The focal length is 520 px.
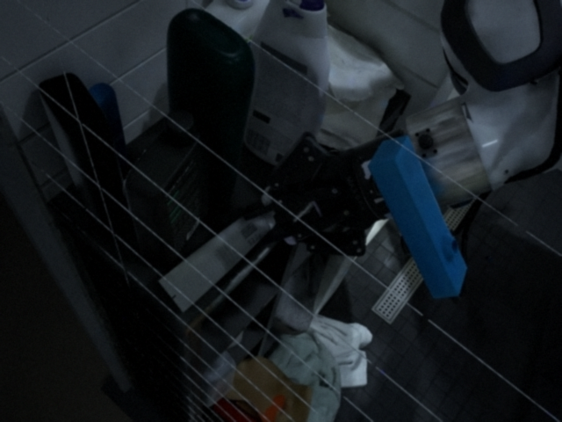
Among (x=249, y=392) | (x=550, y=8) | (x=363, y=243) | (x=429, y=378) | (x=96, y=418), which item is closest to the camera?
(x=550, y=8)

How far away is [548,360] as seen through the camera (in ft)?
4.670

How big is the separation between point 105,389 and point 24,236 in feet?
1.863

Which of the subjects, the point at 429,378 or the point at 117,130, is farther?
the point at 429,378

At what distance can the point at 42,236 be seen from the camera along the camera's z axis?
2.044 ft

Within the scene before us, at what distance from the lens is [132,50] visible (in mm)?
526

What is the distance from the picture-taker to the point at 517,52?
1.290 ft

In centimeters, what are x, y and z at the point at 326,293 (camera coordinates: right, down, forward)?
(11.5, 20.8, 131.4)

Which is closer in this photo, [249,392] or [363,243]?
[363,243]

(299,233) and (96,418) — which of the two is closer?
(299,233)

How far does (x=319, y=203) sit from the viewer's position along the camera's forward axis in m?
0.499

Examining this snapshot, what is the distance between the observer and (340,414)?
139.3cm

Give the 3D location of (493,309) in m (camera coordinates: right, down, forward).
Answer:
(0.662, 0.305, 1.613)

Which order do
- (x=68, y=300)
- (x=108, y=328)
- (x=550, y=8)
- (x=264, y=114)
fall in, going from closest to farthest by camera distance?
(x=550, y=8), (x=264, y=114), (x=68, y=300), (x=108, y=328)

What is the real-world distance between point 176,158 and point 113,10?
0.151 meters

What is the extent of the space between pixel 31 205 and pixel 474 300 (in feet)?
4.587

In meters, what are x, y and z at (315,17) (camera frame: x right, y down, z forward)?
(0.031, -0.171, 0.457)

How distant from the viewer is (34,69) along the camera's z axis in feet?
1.451

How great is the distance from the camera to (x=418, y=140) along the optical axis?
0.424m

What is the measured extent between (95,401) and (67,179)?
3.300ft

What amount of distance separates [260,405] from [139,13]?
83.0 cm

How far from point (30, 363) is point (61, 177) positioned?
1055mm

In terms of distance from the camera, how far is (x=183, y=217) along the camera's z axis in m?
0.513
